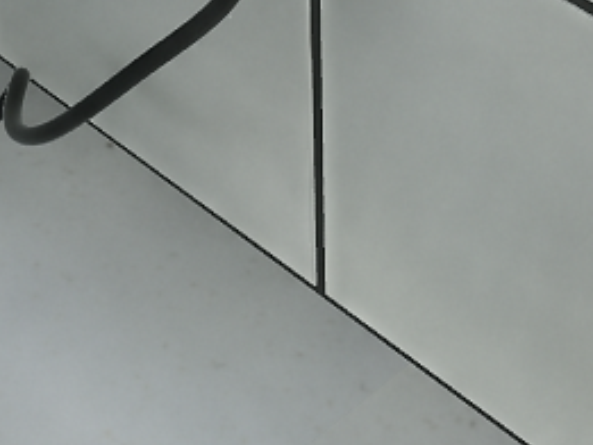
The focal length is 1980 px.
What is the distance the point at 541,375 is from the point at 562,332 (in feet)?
0.090

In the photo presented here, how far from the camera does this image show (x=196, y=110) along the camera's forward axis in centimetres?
74.1

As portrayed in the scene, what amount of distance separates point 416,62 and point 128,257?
0.187 m

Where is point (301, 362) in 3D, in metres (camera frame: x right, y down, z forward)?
(0.002, 0.051, 0.724)

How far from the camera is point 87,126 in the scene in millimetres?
816

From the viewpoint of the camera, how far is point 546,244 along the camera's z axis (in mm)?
619

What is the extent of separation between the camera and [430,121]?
631mm

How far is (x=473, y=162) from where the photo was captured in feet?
2.050

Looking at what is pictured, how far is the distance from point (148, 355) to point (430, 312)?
0.108 meters

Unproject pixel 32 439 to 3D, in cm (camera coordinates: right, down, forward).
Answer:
(-9.2, 7.6, 70.2)

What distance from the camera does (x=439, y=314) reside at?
688mm

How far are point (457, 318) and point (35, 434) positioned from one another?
0.154 meters

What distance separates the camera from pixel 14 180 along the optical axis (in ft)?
2.606

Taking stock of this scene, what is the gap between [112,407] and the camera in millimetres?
712

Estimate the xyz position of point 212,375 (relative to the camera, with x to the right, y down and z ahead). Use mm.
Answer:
(-30, 55, 721)

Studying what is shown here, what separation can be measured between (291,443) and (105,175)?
155 mm

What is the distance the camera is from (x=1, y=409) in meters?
0.712
